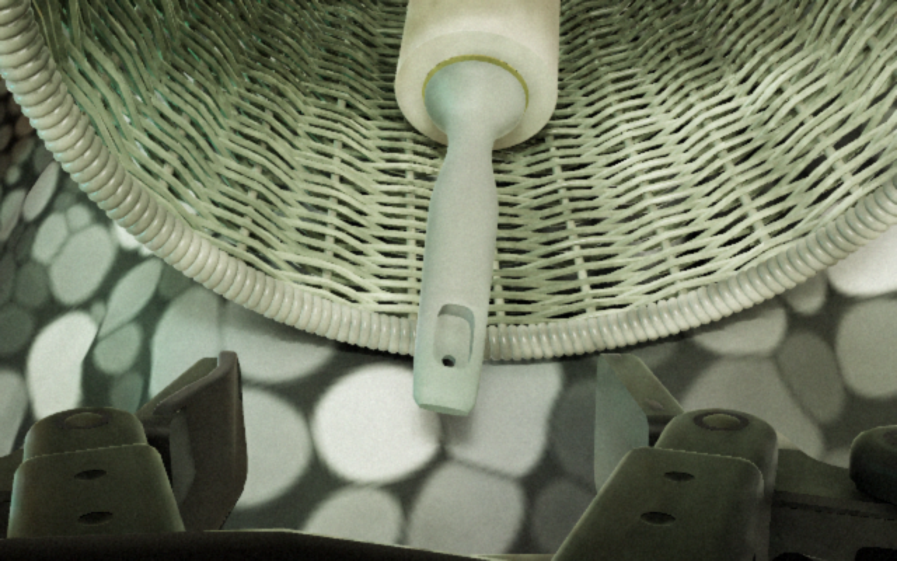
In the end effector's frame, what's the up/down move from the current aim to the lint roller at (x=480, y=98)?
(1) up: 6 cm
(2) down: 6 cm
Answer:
1
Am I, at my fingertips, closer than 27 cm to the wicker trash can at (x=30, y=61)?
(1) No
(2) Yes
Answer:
2
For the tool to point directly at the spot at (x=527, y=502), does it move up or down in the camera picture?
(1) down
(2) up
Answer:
1
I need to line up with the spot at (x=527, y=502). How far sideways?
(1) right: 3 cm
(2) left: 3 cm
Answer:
1
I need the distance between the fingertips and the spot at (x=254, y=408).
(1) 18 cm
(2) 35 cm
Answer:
1
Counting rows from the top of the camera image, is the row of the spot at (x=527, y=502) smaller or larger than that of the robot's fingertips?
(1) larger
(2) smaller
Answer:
1
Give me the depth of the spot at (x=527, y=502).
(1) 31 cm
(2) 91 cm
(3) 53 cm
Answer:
1
